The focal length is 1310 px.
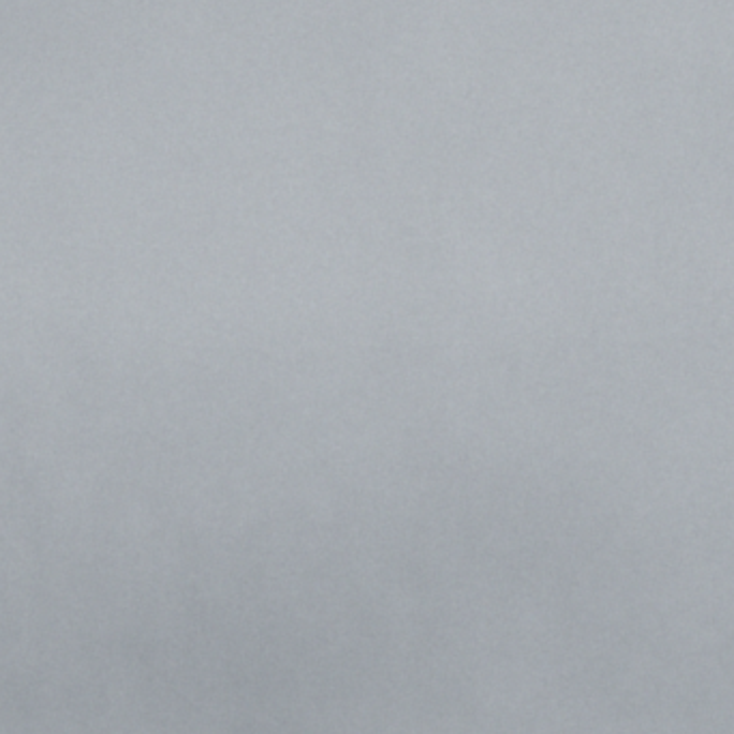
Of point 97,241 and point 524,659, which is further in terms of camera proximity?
point 524,659

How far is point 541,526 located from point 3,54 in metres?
0.207

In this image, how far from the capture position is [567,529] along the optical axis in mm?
396

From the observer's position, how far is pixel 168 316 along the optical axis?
1.219ft

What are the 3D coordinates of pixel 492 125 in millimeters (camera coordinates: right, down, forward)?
(36, -69, 372)

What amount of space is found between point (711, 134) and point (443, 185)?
0.260ft

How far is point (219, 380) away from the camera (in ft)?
1.235

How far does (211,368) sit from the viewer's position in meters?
0.376

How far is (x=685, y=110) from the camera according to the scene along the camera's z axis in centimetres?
37.7

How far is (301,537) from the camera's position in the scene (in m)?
0.387

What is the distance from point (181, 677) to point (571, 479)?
0.129 meters

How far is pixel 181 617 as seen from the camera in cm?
38.7

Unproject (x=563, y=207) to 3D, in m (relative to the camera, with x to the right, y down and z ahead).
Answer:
(0.057, -0.046, 0.378)

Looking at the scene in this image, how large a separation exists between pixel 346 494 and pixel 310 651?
1.91 inches

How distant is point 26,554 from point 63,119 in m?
0.126

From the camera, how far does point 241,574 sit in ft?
1.269

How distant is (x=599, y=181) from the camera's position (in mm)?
378

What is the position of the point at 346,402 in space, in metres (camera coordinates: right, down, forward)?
(-0.006, 0.010, 0.382)

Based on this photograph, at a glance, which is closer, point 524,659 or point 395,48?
point 395,48

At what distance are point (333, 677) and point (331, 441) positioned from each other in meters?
0.071
